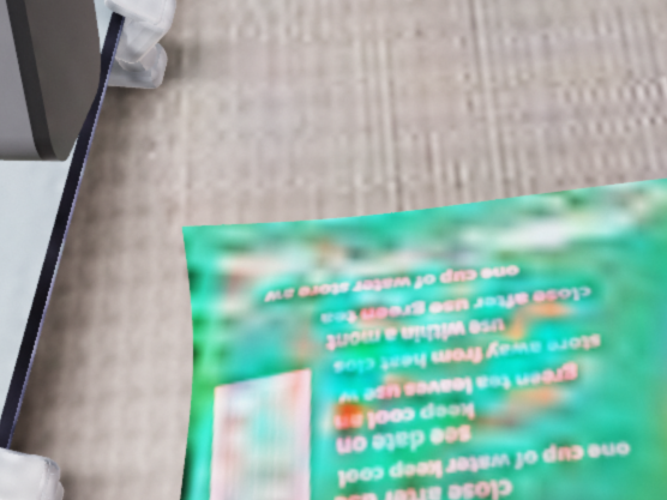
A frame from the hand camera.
Input: does the camera sit more than 10cm from the surface at (x=569, y=241)
Return a boolean.
Output: true
Input: Along the optical axis, what's the offset from the surface at (x=382, y=320) to the surface at (x=181, y=190)? (in centimeters)
Output: about 16.7cm
Input: which one is more distant the surface at (x=642, y=119) or the surface at (x=656, y=202)
Output: the surface at (x=642, y=119)
Input: Distance of the surface at (x=521, y=173) from the lens? (in centimeters)
Output: about 31.3cm
Input: Checking: how far is the surface at (x=212, y=341) from my camera right now? (in centimeters)
Output: about 16.4cm
Input: how far apart the surface at (x=212, y=341) and the surface at (x=656, y=202)
(in centimeters)
Output: about 7.3cm
